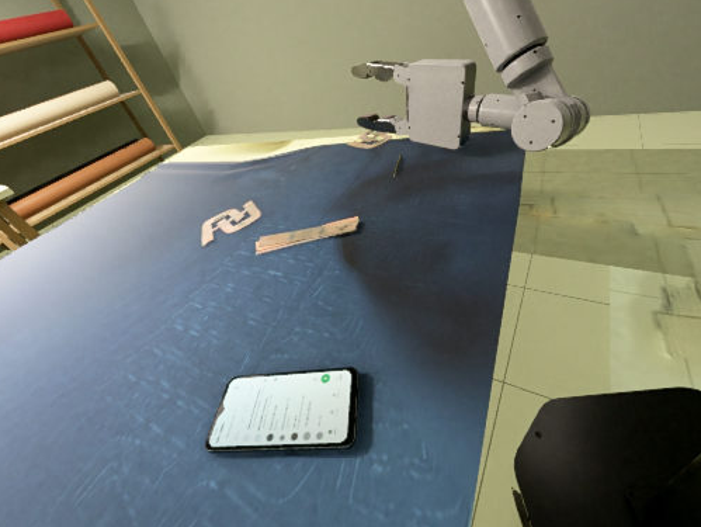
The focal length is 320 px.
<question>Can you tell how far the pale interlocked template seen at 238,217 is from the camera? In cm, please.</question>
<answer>70.1</answer>
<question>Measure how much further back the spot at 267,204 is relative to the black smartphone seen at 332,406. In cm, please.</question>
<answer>38.3</answer>
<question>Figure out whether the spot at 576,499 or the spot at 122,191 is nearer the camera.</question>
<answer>spot at 576,499</answer>
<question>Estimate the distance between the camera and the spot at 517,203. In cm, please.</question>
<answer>49.5</answer>
